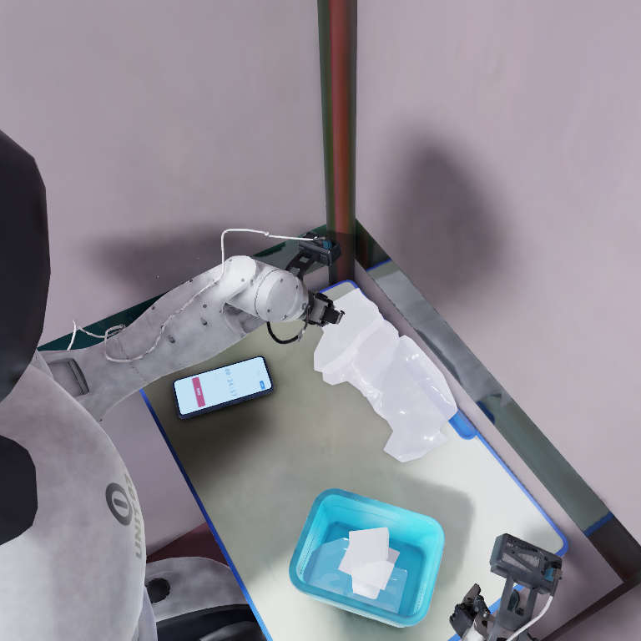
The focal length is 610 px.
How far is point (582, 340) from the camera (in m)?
0.715
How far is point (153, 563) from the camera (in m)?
1.315
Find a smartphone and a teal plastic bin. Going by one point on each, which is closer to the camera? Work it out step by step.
Smartphone: pixel (256, 381), depth ≈ 108.4 cm
Teal plastic bin: pixel (421, 541), depth ≈ 91.2 cm
Compare the depths: 91.2 < 108.4
Closer: teal plastic bin
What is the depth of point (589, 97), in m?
0.553
